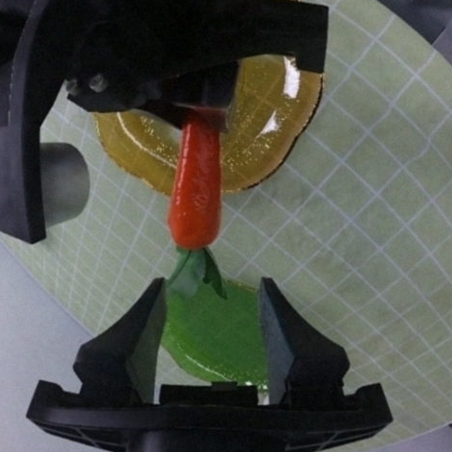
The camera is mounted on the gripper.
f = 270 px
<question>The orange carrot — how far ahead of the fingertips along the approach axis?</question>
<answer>About 1.6 inches along the axis.</answer>
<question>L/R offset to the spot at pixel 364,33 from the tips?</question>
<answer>Best guess: 5.2 inches to the right.</answer>
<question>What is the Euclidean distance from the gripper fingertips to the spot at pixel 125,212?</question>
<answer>About 10.0 inches.</answer>
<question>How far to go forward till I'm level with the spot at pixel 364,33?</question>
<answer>Approx. 4.8 inches.</answer>
